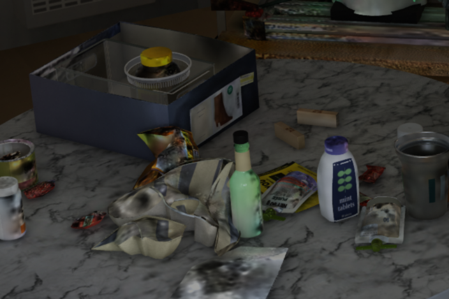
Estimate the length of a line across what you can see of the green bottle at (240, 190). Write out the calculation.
Actual size ≈ 5.0 cm
Opposite edges: (229, 191), (260, 189)
Apparent size = √((260 - 229)² + (191 - 189)²) = 31 px
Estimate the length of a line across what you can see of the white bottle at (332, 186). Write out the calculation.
Actual size ≈ 6.7 cm
Opposite edges: (317, 187), (358, 185)
Apparent size = √((358 - 317)² + (187 - 185)²) = 41 px
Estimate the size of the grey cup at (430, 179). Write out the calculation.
Actual size ≈ 14.4 cm
Opposite edges: (421, 131), (438, 218)
Apparent size = √((438 - 421)² + (218 - 131)²) = 89 px
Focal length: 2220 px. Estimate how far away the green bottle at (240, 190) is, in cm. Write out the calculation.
Distance = focal length · actual size / apparent size = 2220 · 5.0 / 31 = 358.1 cm
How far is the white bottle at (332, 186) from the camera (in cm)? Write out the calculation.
Distance = focal length · actual size / apparent size = 2220 · 6.7 / 41 = 362.8 cm
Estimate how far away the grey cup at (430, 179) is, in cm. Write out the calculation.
Distance = focal length · actual size / apparent size = 2220 · 14.4 / 89 = 359.2 cm
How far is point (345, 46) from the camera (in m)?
4.317
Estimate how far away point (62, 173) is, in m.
3.826
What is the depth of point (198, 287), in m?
3.412
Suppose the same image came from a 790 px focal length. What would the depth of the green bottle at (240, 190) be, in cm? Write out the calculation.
Distance = focal length · actual size / apparent size = 790 · 5.0 / 31 = 127.4 cm
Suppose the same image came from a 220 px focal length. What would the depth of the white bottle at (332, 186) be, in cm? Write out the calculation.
Distance = focal length · actual size / apparent size = 220 · 6.7 / 41 = 36.0 cm
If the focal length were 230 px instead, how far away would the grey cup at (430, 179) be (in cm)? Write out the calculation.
Distance = focal length · actual size / apparent size = 230 · 14.4 / 89 = 37.2 cm
